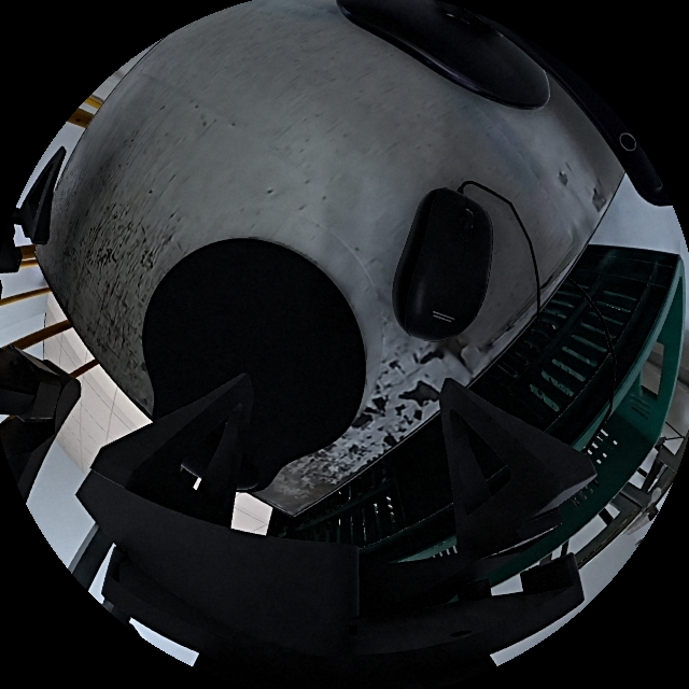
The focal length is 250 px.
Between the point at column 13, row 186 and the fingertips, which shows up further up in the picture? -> In the picture, the point at column 13, row 186 appears further up.
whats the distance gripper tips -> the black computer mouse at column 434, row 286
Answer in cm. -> Distance is 7.1 centimeters.
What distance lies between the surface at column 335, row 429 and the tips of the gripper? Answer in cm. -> 9.2 centimeters in a straight line.
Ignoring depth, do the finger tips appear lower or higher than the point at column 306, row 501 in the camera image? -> The finger tips are higher in the camera image.
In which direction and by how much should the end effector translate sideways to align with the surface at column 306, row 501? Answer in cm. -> Roughly 4.3 centimeters to the left.
